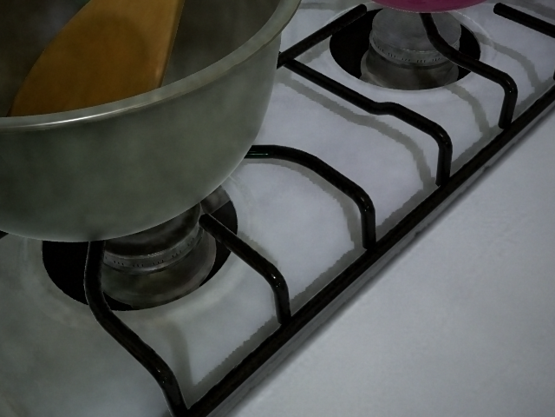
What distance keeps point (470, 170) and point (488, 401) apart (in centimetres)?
12.6

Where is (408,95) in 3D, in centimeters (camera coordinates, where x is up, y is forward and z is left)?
(7.0, 41.6, -8.2)

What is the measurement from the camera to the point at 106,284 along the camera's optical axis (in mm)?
344

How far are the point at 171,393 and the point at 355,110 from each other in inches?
9.13

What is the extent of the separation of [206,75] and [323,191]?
17.9cm

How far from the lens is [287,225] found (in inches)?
13.72

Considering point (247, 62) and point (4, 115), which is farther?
point (4, 115)

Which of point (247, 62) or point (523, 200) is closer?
point (247, 62)

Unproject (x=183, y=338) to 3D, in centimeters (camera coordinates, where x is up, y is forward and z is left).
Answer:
(-5.9, 30.3, 4.3)

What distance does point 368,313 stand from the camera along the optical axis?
0.920 ft

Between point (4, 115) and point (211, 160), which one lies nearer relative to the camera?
point (211, 160)

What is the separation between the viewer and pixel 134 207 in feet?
0.747

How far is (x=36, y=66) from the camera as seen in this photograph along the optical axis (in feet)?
0.963

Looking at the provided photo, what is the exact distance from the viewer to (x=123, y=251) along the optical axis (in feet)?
1.041

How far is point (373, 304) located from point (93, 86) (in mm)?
154

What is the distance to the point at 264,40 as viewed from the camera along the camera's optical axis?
20.8cm

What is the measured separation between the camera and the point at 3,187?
0.686ft

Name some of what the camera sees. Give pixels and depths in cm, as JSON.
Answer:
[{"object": "burner grate", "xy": [372, 253], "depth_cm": 30.0}]
